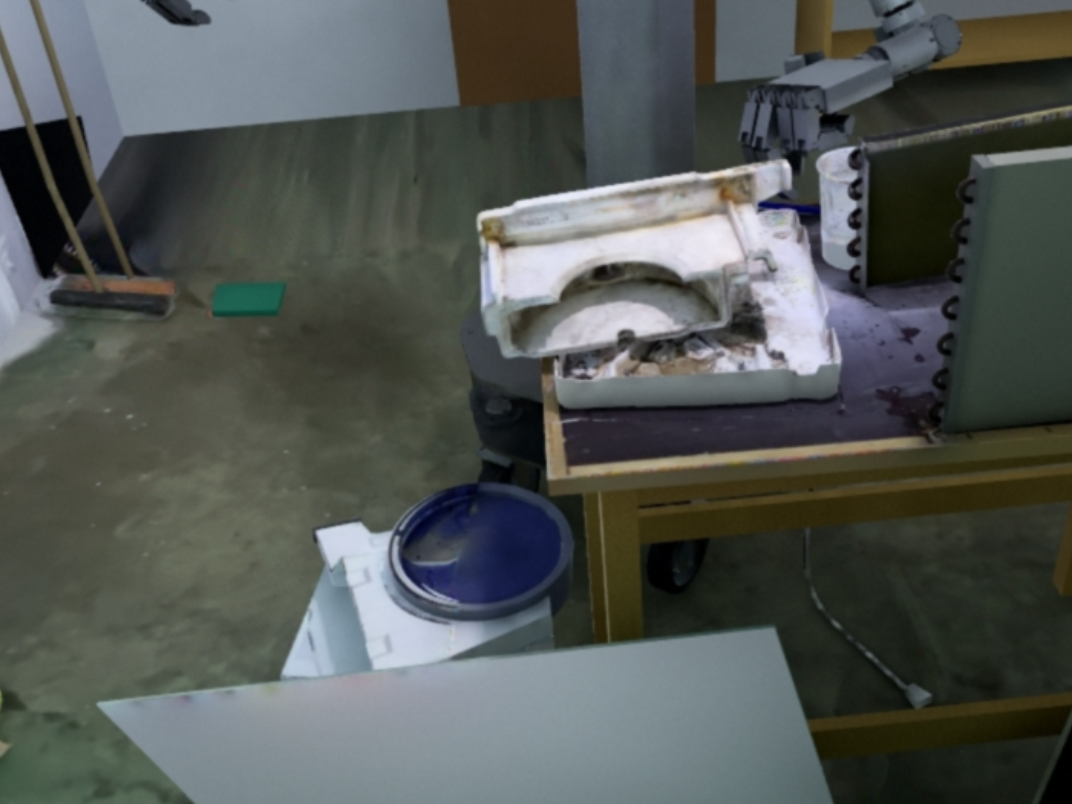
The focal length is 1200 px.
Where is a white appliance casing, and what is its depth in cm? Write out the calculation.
Position in the image: (411, 639)
Opposite edges: (353, 603), (572, 546)
Span in pixels = sqrt((572 - 353)**2 + (603 - 546)**2) = 226 px
Real span ~ 30.0 cm
Distance from the camera = focal length * real span / span in pixels = 1200 * 30.0 / 226 = 159.3 cm
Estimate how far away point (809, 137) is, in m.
1.529
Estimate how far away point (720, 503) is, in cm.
195.1
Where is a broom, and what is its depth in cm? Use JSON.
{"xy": [150, 308], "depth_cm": 308.7}
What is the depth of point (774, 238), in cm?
159.2
